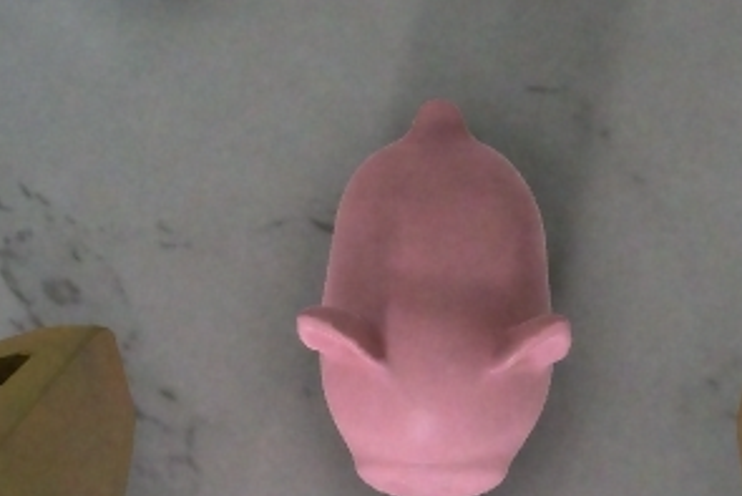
The pink toy at column 418, row 240 — how wide is it in reality?
A) 1.3 in B) 4.9 in C) 2.5 in
A
What length does the pink toy at column 418, row 240 have?
A) 1.8 in B) 0.8 in C) 0.4 in D) 3.9 in
A
